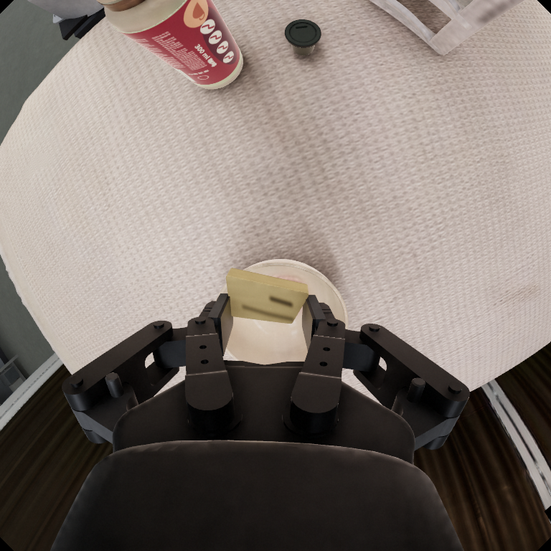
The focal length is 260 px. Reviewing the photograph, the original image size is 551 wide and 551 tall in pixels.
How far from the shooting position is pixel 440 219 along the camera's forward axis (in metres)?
0.224

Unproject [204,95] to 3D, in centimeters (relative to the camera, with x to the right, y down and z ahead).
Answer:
(-6.9, -17.3, 20.4)

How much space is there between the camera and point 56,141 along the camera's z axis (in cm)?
22.5

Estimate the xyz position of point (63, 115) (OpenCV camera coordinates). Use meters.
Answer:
(-0.272, -0.205, 0.212)

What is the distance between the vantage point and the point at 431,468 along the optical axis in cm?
52.1

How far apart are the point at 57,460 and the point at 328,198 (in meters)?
0.815

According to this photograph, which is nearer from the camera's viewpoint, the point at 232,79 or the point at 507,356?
the point at 232,79

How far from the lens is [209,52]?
12.9cm

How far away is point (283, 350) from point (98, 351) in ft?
1.011

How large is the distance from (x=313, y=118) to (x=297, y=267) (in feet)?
0.446

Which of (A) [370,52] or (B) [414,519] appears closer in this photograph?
(B) [414,519]

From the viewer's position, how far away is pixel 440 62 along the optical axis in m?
0.162

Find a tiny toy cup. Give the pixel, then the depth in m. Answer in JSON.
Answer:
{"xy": [295, 31], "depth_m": 0.149}

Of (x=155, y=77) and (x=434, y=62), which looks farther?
(x=155, y=77)

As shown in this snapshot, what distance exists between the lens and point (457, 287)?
0.248 meters

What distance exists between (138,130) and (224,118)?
0.097 m

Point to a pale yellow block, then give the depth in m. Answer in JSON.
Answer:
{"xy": [275, 296], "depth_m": 0.147}

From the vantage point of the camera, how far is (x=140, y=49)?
7.18 inches

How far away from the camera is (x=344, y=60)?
0.179 m
